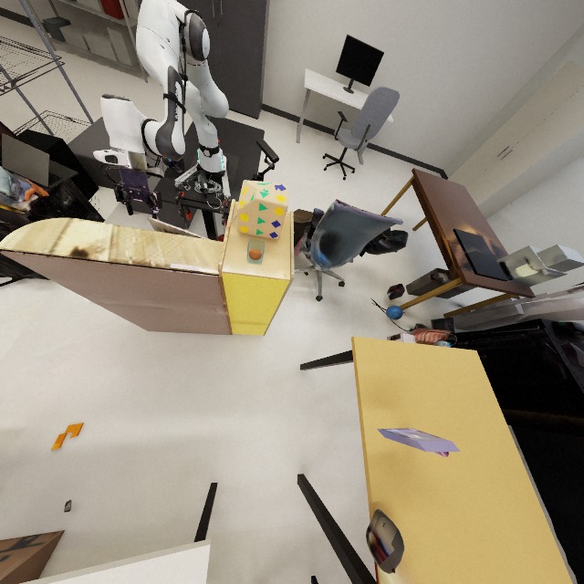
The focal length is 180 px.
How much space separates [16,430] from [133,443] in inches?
23.98

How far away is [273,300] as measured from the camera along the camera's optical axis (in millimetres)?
887

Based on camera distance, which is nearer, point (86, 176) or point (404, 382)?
point (404, 382)

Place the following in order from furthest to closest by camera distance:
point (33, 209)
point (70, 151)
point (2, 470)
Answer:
point (70, 151) > point (33, 209) > point (2, 470)

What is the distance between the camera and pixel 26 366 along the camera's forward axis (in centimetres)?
112.9

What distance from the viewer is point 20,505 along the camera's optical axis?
0.905m

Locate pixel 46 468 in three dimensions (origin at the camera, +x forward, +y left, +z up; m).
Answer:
(0.976, 1.346, -0.970)

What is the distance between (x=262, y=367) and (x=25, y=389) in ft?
4.710

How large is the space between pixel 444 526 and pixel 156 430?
1.485m

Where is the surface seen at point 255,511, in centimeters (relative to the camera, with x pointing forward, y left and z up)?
(110.2, 22.3, -136.1)

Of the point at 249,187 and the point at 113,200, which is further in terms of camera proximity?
the point at 113,200

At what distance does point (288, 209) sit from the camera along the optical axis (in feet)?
7.853

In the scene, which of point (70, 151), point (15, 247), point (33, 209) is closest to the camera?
point (15, 247)

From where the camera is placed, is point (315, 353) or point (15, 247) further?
point (315, 353)

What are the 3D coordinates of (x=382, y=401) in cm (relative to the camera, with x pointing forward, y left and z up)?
(67.0, -34.2, -41.1)

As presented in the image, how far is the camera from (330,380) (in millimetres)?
1559

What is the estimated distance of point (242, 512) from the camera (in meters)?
1.086

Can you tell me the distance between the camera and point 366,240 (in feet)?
4.386

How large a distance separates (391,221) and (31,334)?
246.0 centimetres

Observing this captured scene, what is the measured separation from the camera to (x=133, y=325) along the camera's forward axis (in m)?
1.370

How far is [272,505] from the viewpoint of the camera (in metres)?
1.132

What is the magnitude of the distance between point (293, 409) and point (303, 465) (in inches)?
13.61

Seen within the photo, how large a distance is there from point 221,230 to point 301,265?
96.9 cm
